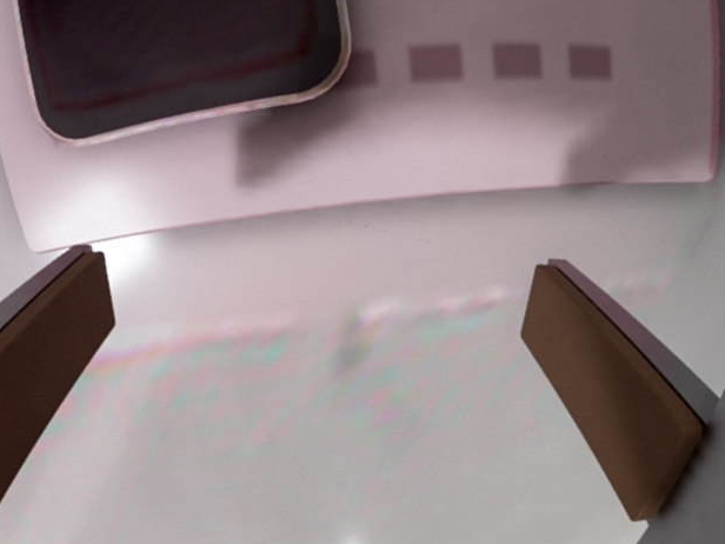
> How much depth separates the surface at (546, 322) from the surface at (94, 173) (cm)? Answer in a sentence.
Subtracting the depth of the surface at (546, 322) from that of the surface at (94, 173) gives 3.6 centimetres.
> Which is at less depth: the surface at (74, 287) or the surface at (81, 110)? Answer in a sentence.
For the surface at (74, 287) versus the surface at (81, 110), closer to the camera is the surface at (74, 287).
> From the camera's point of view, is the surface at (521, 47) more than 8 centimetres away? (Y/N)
Y
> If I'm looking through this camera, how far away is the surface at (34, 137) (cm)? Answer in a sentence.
The depth at the surface at (34, 137) is 10.9 centimetres.
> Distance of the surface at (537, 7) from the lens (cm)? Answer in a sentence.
The depth at the surface at (537, 7) is 10.7 centimetres.
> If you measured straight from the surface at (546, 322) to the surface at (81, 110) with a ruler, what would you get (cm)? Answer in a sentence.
The actual distance between the surface at (546, 322) and the surface at (81, 110) is close to 10.7 centimetres.
